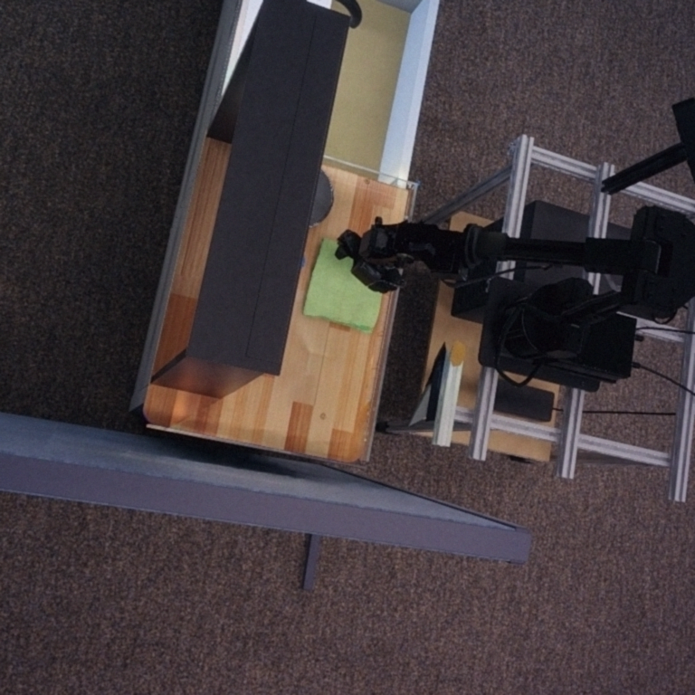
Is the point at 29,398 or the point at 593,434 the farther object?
the point at 593,434

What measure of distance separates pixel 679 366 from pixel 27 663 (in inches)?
58.82

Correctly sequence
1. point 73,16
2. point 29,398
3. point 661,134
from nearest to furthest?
point 29,398 → point 73,16 → point 661,134

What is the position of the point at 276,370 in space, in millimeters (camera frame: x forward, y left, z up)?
(698, 60, -20)

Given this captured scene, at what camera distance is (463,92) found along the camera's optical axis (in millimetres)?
1801

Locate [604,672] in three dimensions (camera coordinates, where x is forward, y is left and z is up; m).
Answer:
(1.754, -0.549, -0.696)

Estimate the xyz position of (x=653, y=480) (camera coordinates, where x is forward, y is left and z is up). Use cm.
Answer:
(184.6, -69.0, -30.0)

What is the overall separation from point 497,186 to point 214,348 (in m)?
0.83

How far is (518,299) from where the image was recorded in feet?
3.76

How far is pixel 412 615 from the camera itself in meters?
1.63

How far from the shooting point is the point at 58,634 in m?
1.43

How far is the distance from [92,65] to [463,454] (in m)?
1.06

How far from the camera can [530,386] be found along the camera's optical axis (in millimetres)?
1540

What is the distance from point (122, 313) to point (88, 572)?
468 mm

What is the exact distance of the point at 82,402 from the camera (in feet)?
4.86

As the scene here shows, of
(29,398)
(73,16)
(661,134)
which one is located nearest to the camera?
(29,398)

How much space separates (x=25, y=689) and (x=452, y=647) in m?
0.80

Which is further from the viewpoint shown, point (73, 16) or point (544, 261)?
point (73, 16)

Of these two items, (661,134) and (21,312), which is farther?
(661,134)

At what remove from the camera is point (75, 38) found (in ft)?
5.08

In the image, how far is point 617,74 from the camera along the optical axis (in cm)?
193.8

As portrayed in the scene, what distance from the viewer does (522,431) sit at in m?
1.19

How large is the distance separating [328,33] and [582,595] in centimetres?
140.0
